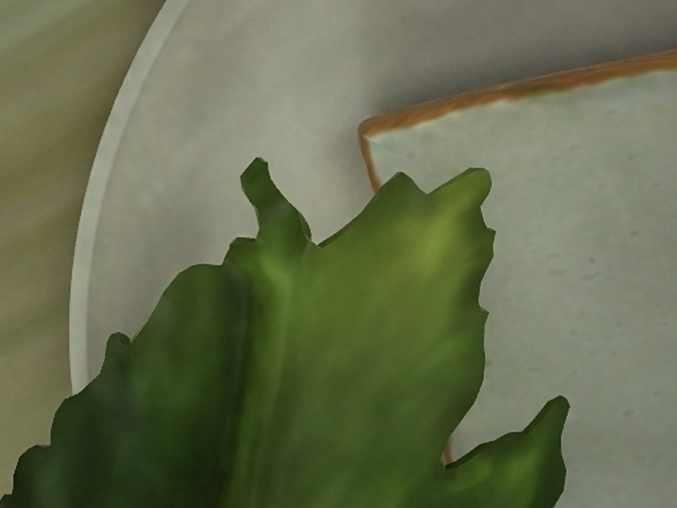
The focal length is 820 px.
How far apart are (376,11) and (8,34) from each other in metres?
0.070

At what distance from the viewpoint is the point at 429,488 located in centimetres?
7.9

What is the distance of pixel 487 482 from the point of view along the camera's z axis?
0.080 meters

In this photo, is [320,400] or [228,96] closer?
[320,400]

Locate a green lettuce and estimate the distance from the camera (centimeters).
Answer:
(325, 420), 7.3 centimeters

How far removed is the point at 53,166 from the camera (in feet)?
0.531

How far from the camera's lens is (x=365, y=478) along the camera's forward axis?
0.075m

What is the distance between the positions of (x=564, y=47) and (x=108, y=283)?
0.093 m

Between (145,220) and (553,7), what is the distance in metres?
0.083

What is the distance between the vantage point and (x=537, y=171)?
137mm

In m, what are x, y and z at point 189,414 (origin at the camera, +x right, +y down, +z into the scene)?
(-0.014, 0.015, 0.076)

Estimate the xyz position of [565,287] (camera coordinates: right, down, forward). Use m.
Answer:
(0.040, 0.006, 0.143)

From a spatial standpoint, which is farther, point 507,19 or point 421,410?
point 507,19

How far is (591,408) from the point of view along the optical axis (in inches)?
5.87

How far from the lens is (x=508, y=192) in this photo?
138 mm

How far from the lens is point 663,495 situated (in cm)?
15.3

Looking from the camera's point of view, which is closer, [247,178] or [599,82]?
[247,178]

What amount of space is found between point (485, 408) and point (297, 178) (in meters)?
0.055
